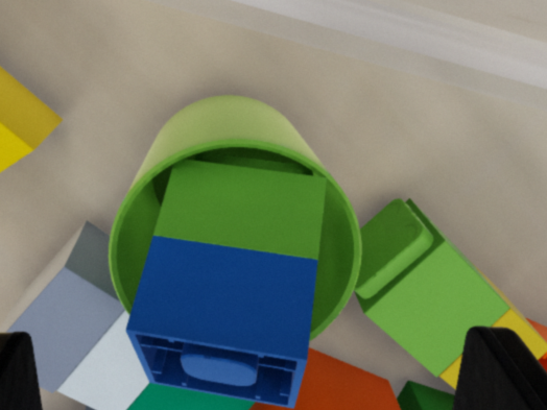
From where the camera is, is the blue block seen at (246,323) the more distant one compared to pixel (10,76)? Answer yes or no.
no
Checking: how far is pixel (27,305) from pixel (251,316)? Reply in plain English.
Between pixel (27,305) and pixel (251,316), the distance is 8.6 centimeters.
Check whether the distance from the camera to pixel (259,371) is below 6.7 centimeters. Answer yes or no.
no
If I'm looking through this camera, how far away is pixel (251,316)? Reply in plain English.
The camera is separated from pixel (251,316) by 10.3 centimeters.
